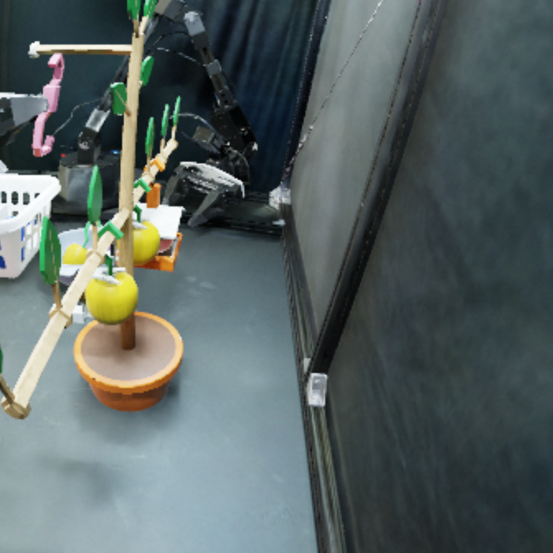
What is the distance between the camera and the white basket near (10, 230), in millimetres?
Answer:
520 mm
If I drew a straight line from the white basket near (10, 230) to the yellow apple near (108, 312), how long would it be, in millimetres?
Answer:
322 mm
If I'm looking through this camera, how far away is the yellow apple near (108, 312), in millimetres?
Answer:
329 mm
